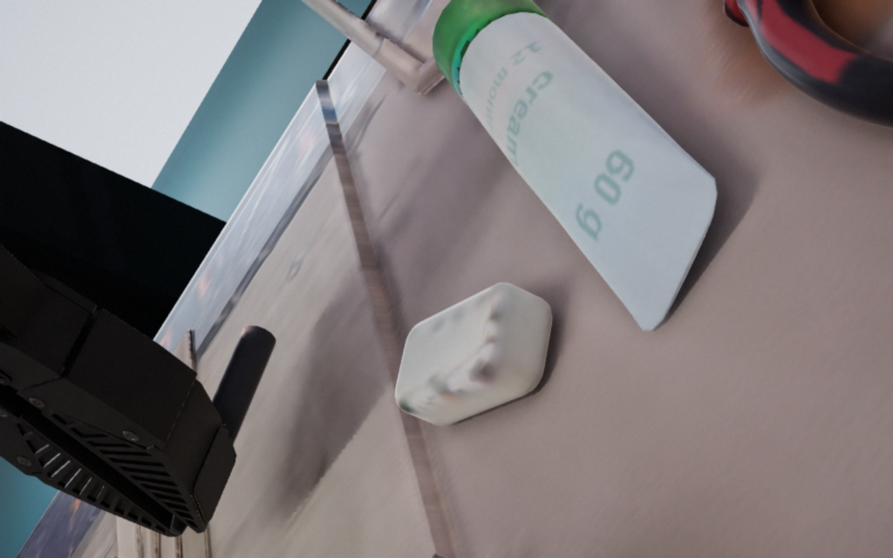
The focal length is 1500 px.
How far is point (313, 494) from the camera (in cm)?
45.8
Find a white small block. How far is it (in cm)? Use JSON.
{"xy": [476, 368], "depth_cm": 37.0}
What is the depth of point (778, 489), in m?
0.285
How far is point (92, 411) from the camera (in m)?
0.416
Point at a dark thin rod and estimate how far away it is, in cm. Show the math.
Position in the image: (225, 398)
Edges: (222, 375), (256, 389)
Size in the image = √((256 - 222)² + (389 - 375)²) = 37 px
Actual size ≈ 1.2 cm
Depth = focal length × actual size / size in the image = 1500 × 1.2 / 37 = 48.6 cm
